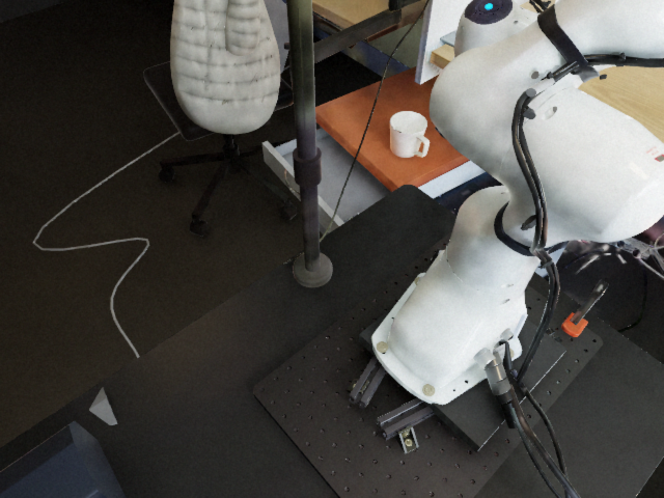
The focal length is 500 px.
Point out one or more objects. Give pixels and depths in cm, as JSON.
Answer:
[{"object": "chair", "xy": [245, 81], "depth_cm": 130.6}, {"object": "small grey wedge", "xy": [102, 402], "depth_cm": 71.1}, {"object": "white mug", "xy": [410, 137], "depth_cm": 125.4}]

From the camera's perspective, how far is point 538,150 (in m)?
0.444

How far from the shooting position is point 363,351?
761mm

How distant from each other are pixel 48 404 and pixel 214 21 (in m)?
1.186

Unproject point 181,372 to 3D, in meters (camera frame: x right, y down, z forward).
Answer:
(-0.225, 0.185, 0.746)

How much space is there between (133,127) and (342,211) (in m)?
1.428

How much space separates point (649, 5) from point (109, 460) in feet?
2.532

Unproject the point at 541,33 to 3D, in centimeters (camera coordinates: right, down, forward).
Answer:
(18.5, -19.1, 44.4)

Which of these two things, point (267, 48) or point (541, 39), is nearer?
point (541, 39)

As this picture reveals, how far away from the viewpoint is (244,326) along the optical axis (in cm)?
79.7

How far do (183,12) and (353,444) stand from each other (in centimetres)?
100.2

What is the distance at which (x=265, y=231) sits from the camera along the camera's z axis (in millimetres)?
1907

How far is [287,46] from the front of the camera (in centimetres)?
76.7

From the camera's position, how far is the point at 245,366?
754 millimetres

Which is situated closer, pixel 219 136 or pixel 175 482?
pixel 175 482

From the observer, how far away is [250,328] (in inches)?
31.30

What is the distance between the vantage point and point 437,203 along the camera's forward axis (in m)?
0.975

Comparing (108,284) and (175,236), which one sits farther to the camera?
(175,236)
